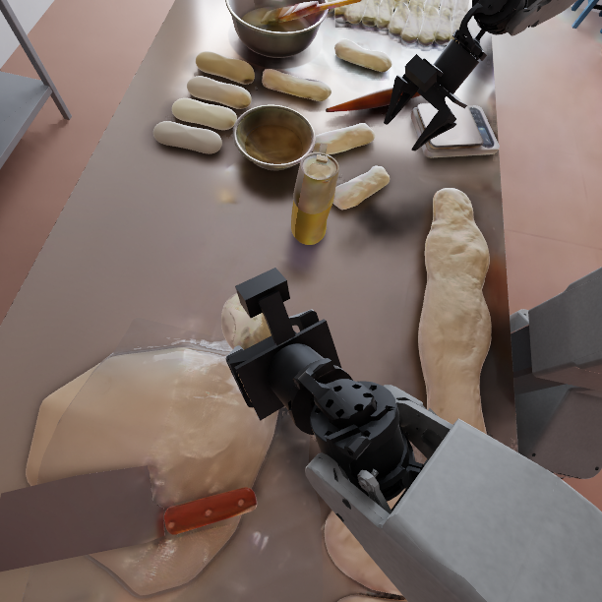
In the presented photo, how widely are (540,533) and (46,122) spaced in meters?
2.248

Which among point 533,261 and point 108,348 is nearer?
point 108,348

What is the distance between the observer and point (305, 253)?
675mm

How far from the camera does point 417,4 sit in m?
0.989

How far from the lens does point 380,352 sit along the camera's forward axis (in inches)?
24.31

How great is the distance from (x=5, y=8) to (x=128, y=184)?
1258 millimetres

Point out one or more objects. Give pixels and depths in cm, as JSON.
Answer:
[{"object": "cream dough log", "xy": [240, 99], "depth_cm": 77.5}, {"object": "knife", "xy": [21, 524], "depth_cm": 42.2}, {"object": "long cream dough rope", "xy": [447, 263], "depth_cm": 65.4}]

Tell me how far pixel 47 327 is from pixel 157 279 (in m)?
0.180

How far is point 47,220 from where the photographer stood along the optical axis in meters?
1.525

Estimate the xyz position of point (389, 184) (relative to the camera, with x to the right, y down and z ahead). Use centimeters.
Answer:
(18.4, -24.4, 75.9)

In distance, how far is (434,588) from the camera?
19.2 cm

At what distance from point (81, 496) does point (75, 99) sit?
2017 millimetres

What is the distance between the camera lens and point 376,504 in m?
0.215

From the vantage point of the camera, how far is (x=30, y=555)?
0.413 meters

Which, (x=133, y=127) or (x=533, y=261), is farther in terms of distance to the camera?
(x=533, y=261)

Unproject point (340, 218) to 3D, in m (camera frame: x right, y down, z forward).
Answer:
(0.078, -0.162, 0.713)

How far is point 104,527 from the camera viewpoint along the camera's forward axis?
1.417 feet

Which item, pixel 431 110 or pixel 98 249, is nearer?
pixel 98 249
